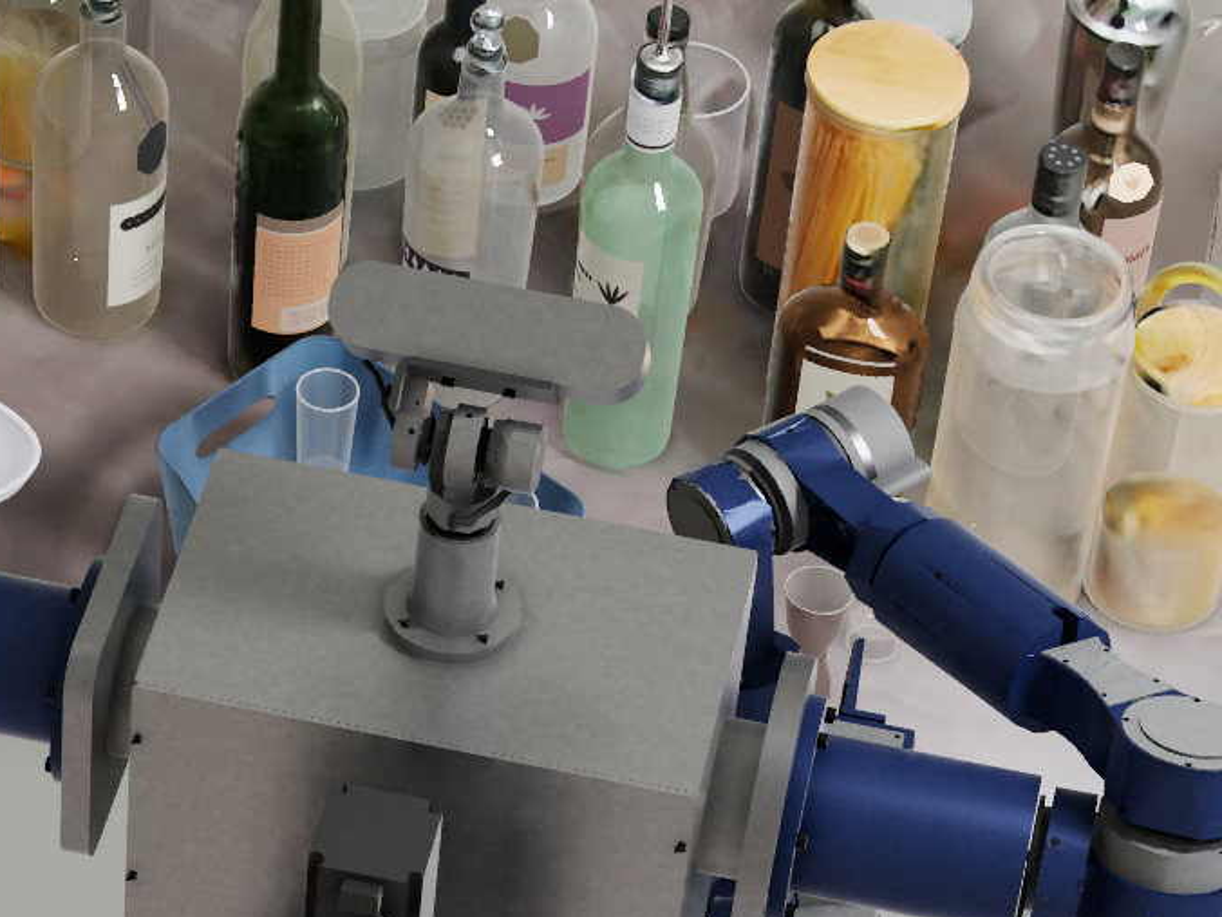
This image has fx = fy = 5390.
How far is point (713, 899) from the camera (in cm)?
300.4
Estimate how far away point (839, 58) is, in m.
3.338
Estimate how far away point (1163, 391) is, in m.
3.245
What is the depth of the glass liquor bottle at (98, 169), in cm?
348.5
